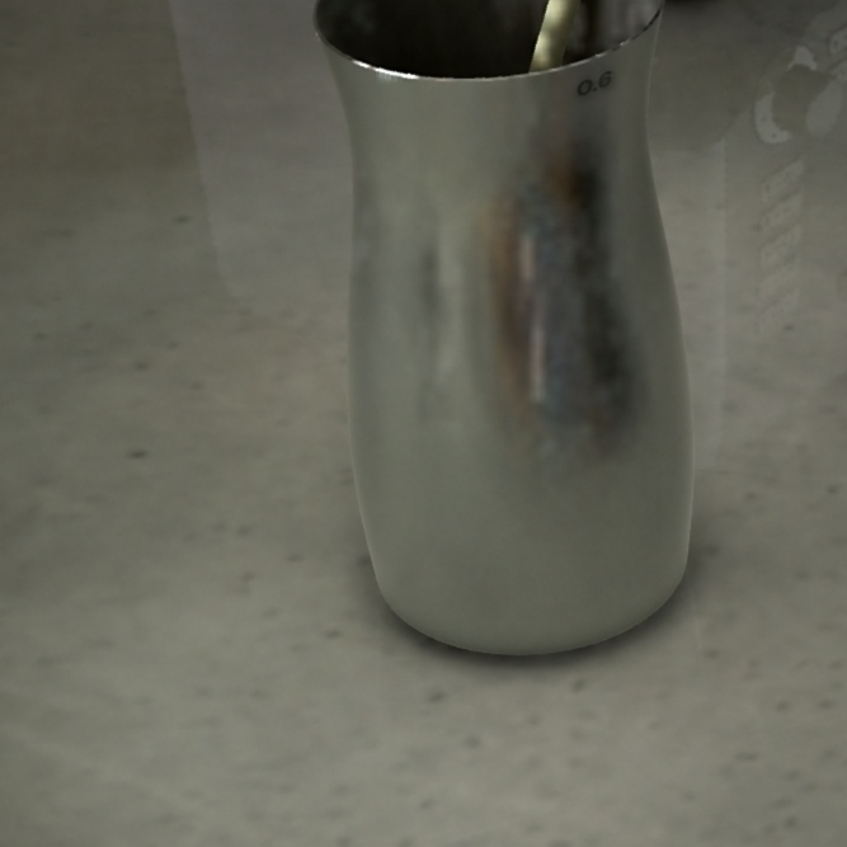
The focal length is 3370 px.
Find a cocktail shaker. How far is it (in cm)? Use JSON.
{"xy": [508, 523], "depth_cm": 80.2}
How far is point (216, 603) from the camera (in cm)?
85.8
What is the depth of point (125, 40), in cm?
114.8
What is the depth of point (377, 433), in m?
0.809
